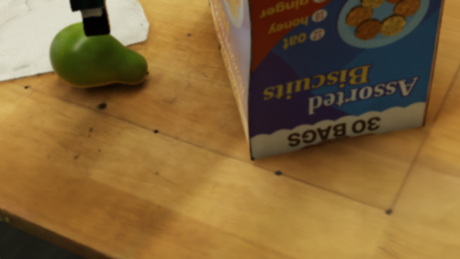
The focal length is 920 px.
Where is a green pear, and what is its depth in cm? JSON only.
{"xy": [83, 65], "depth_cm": 89.3}
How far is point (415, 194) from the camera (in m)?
0.768
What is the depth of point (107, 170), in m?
0.843
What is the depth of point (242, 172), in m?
0.816
